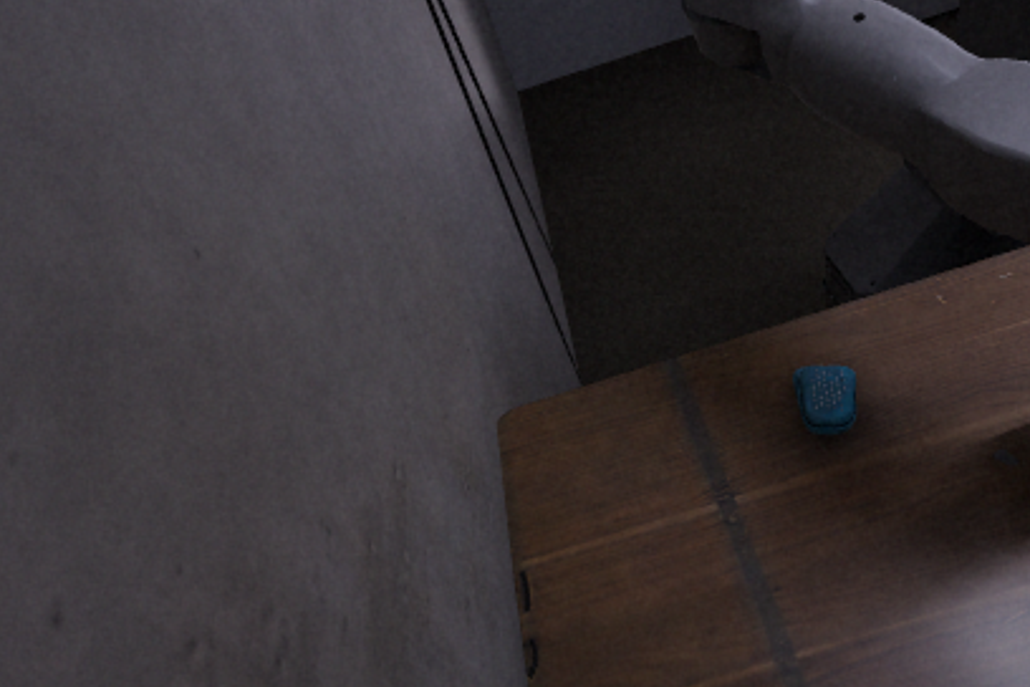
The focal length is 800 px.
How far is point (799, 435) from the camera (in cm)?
85.4
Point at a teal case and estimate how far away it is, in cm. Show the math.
Location: (834, 400)
Edge pixels: (797, 400), (855, 400)
Apparent size = 855 - 797 = 58 px
True size ≈ 5.9 cm
Distance = focal length × true size / apparent size = 800 × 5.9 / 58 = 81.4 cm
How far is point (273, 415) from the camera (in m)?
0.43
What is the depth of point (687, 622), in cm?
74.7
